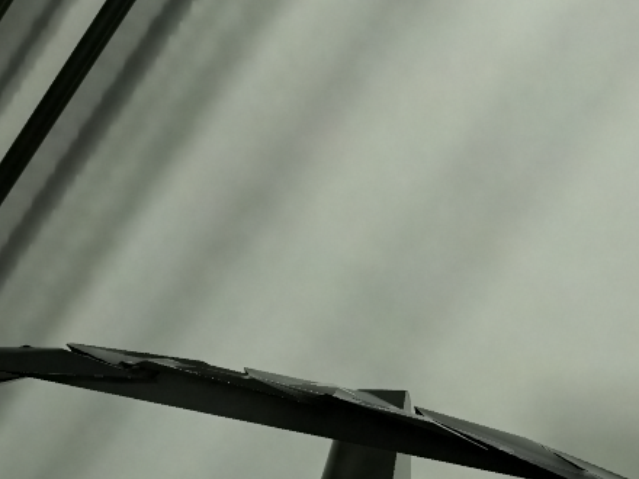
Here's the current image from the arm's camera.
I want to know how far the surface at x=545, y=327 is from the camera.
Approximately 55.8 centimeters.

Which of the surface at x=407, y=457 and the surface at x=296, y=462 is the camera farther from?
My answer is the surface at x=296, y=462.

the depth at the surface at x=532, y=186?
It's roughly 55.1 centimeters from the lens.

I'd like the distance from the camera to the surface at x=539, y=128.
It's 54.6 centimeters away.

Estimate the camera's range to the surface at x=249, y=468.
Around 60.3 centimeters.

The surface at x=376, y=61: more than 100 centimeters from the lens or not? Return a boolean.
false

Between the surface at x=296, y=462 and the surface at x=545, y=327, how far is it?
roughly 12.5 centimeters

